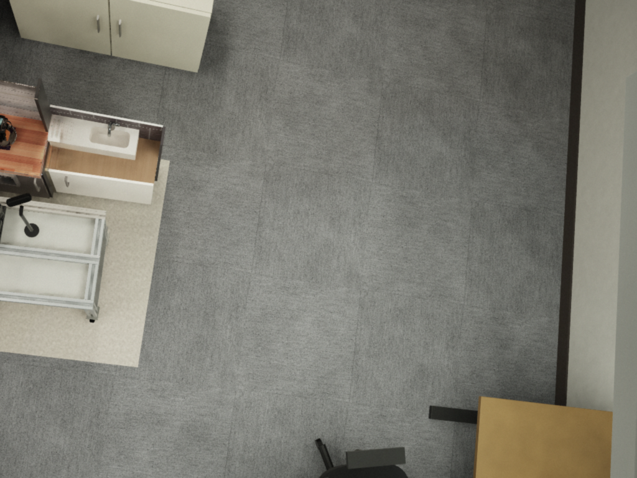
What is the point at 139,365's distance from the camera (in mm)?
3838

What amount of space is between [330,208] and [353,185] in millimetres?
184

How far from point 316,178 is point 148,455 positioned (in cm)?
166.7

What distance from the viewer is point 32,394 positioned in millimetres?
3699

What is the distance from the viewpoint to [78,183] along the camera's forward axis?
3.64 meters

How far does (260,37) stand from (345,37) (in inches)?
19.19

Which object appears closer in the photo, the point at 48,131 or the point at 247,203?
the point at 48,131

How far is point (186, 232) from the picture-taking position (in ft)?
13.13

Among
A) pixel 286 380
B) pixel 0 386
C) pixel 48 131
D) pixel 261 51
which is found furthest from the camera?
pixel 261 51

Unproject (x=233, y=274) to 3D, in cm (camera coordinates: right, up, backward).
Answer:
(-44.1, -18.6, -402.3)

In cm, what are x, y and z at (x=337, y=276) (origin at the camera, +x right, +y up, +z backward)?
(10.2, -20.2, -415.5)

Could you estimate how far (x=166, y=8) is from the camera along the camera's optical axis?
3429 mm

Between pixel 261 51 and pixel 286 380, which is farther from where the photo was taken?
pixel 261 51

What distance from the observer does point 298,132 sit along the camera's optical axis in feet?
13.90

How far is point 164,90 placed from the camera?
409.7 cm

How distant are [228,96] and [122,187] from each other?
0.87 meters

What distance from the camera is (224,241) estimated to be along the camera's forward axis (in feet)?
13.26
